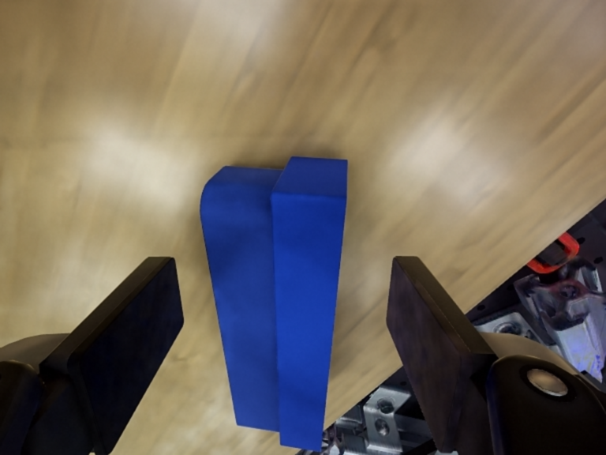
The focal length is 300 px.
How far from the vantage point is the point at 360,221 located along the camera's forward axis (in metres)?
0.115

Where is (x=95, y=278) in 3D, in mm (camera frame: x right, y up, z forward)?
(-87, -21, 126)

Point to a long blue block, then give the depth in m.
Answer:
(250,219), 0.081 m

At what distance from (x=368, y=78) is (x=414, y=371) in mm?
80

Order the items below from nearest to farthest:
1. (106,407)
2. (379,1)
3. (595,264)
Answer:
(106,407) < (379,1) < (595,264)

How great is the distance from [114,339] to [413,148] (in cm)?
9.8

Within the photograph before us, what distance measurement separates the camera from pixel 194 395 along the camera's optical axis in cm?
17.0

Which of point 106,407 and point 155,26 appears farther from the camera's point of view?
point 155,26

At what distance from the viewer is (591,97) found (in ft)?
0.311

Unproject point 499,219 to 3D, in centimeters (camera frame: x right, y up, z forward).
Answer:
(7.6, 0.3, 11.6)

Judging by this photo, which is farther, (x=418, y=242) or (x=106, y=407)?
(x=418, y=242)

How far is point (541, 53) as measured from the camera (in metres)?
0.088

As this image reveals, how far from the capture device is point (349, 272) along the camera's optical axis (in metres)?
0.128

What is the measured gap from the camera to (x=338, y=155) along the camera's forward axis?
0.102 meters

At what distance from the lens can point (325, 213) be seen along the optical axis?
75 mm

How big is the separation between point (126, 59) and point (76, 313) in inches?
4.46

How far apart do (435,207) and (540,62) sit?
2.06 inches

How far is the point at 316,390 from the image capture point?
0.372 ft
